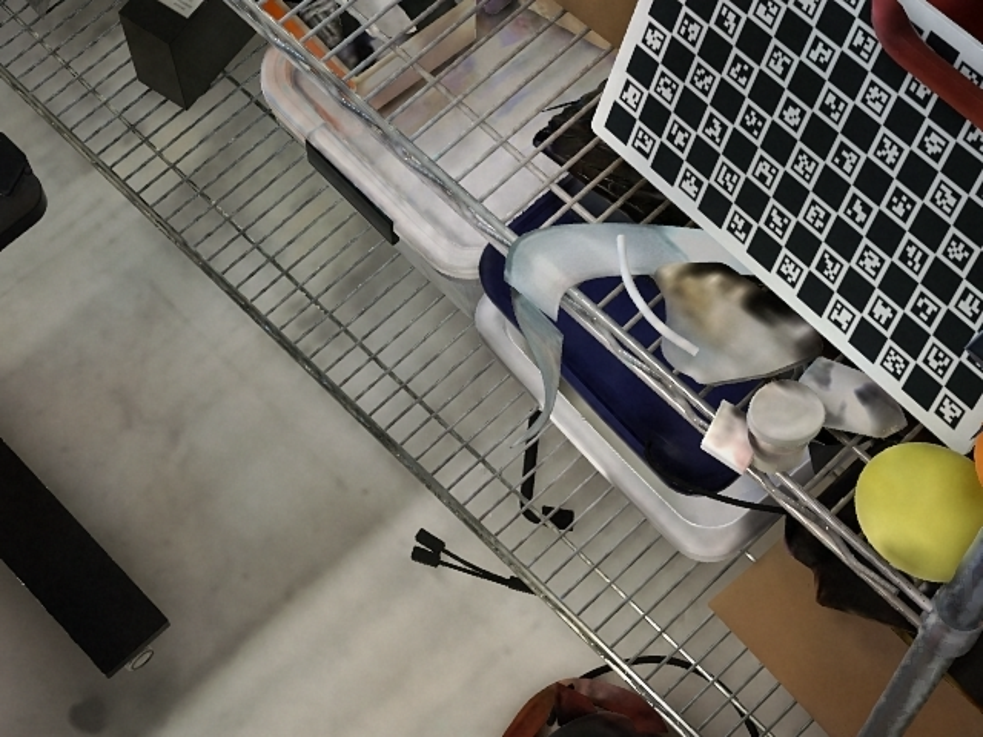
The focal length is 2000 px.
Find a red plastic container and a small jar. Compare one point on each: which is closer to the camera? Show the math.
Red plastic container: at (953, 92), depth ~ 97.1 cm
Small jar: at (782, 412), depth ~ 108.7 cm
Compare the depths: 97.1 < 108.7
Answer: red plastic container
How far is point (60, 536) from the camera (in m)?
1.792
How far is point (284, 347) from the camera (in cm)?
183.1
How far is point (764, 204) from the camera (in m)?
1.099
